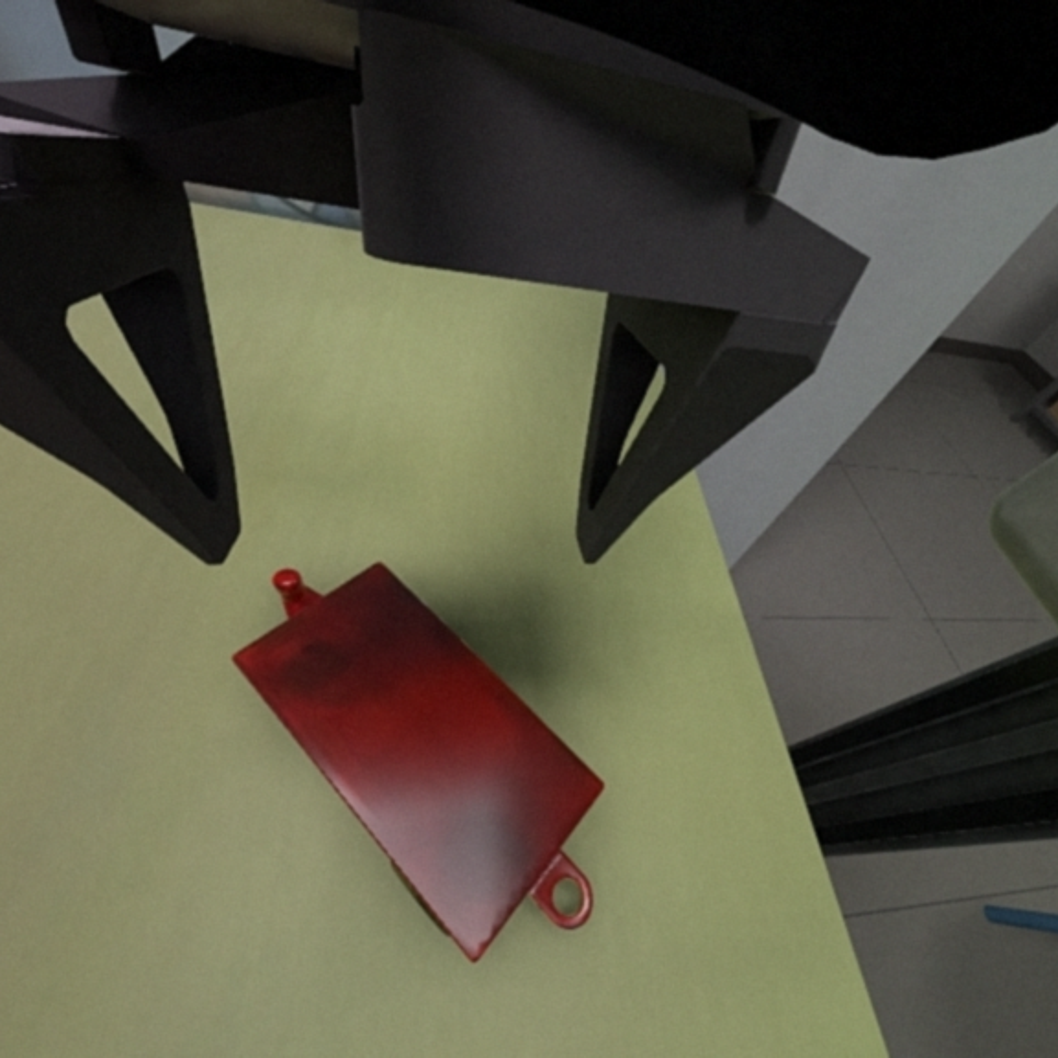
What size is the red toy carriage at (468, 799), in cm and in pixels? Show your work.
True size ≈ 19.3 cm
Edges: (283, 605), (585, 923)
Size in pixels = √((585 - 283)² + (923 - 605)²) = 439 px
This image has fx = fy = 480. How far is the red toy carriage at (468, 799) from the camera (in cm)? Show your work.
Depth = focal length × true size / size in pixels = 480 × 19.3 / 439 = 21.1 cm
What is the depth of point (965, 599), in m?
1.426
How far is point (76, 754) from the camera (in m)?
0.208
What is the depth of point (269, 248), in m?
0.468
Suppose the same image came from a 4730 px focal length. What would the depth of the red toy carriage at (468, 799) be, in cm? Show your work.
Depth = focal length × true size / size in pixels = 4730 × 19.3 / 439 = 207.9 cm
